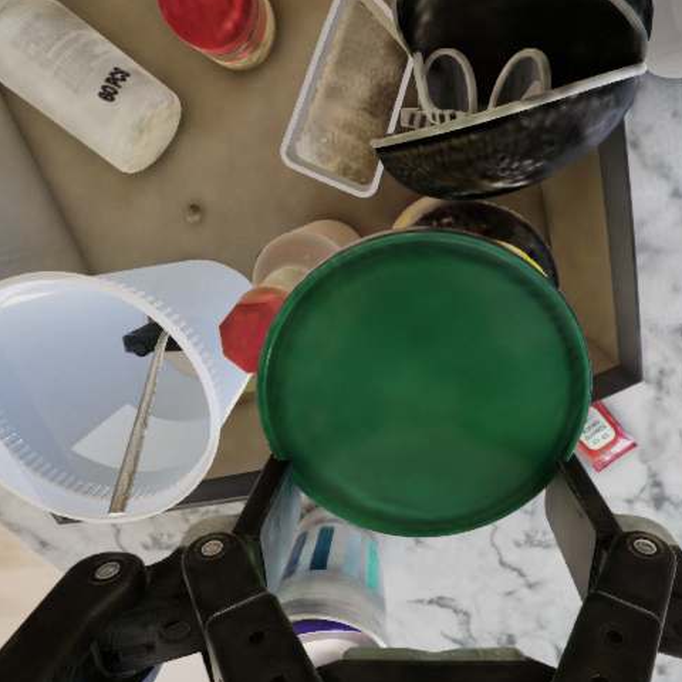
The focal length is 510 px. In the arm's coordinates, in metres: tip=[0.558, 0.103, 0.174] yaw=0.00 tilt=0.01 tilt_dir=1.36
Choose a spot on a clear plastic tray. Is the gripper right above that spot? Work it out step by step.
Clear plastic tray: at (363, 30)
Where the gripper would land: (412, 309)
Error right in the image ≈ -0.028 m
Error up in the image ≈ 0.162 m
Image right, in the arm's axes = (cos(yaw), sin(yaw)) = (cos(0.00), sin(0.00)) = (1.000, 0.000)
Image up, in the arm's axes = (-sin(yaw), cos(yaw)) = (0.000, 1.000)
Move = error right · image right + error up · image up = -0.028 · (1.000, 0.000) + 0.162 · (0.000, 1.000) = (-0.028, 0.162) m
Target = tip + move = (0.558, 0.103) + (-0.028, 0.162) = (0.530, 0.265) m
Distance to move = √((-0.028)² + 0.162²) = 0.164 m
Lined up (within 0.02 m)? 0.164 ≥ 0.02, so no
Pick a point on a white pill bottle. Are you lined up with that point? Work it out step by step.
White pill bottle: at (71, 53)
Where the gripper would land: (412, 309)
Error right in the image ≈ -0.168 m
Error up in the image ≈ 0.141 m
Image right, in the arm's axes = (cos(yaw), sin(yaw)) = (cos(0.00), sin(0.00)) = (1.000, 0.000)
Image up, in the arm's axes = (-sin(yaw), cos(yaw)) = (0.000, 1.000)
Move = error right · image right + error up · image up = -0.168 · (1.000, 0.000) + 0.141 · (0.000, 1.000) = (-0.168, 0.141) m
Target = tip + move = (0.558, 0.103) + (-0.168, 0.141) = (0.390, 0.244) m
Distance to move = √((-0.168)² + 0.141²) = 0.219 m
Lined up (within 0.02 m)? 0.219 ≥ 0.02, so no
